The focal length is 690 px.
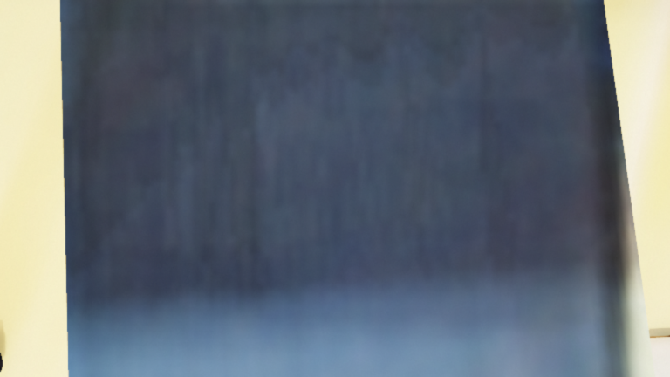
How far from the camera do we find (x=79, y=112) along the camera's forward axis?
0.293 feet

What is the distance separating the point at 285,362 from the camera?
8.4 centimetres

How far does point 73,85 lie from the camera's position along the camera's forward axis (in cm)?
9.0

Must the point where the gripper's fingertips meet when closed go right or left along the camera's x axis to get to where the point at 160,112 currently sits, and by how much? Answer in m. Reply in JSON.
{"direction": "left", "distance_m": 0.024}

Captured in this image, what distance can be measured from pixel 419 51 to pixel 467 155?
0.59 inches

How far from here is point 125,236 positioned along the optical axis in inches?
3.44

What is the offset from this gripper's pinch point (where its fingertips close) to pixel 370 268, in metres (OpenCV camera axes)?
(0.003, 0.003, 0.011)

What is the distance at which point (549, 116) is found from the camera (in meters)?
0.089

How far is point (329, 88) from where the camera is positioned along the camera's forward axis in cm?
8.9

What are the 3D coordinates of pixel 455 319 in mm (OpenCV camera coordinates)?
(15, 16, 86)

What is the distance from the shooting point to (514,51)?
90 mm

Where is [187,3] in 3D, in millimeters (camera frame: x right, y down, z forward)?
(-20, -25, 92)

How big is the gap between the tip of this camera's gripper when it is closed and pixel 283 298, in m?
0.015

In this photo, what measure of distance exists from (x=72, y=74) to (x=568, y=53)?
65 millimetres

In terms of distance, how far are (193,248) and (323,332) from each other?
0.064 feet

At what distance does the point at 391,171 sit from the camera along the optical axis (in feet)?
0.290

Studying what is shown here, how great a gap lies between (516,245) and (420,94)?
2.3 centimetres

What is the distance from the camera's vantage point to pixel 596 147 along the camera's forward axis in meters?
0.088

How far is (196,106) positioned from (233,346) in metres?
0.031

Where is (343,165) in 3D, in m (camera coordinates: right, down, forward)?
(0.001, -0.003, 0.088)

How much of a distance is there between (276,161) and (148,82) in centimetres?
2.0
